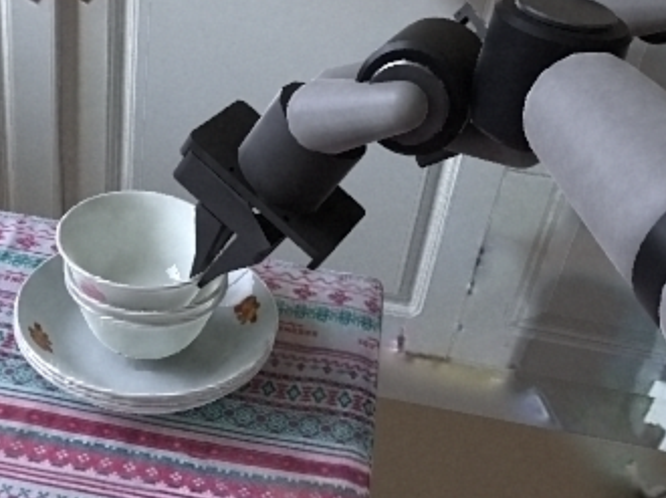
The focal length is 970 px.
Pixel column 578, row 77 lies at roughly forty-two centimetres from the camera.
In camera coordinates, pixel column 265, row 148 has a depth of fifty-three centimetres.
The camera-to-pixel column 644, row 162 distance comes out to thirty-six centimetres.
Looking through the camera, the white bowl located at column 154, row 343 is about sixty-two centimetres away.
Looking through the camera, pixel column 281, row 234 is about fifty-six centimetres away.
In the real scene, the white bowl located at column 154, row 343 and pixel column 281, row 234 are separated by thirteen centimetres, point to point.
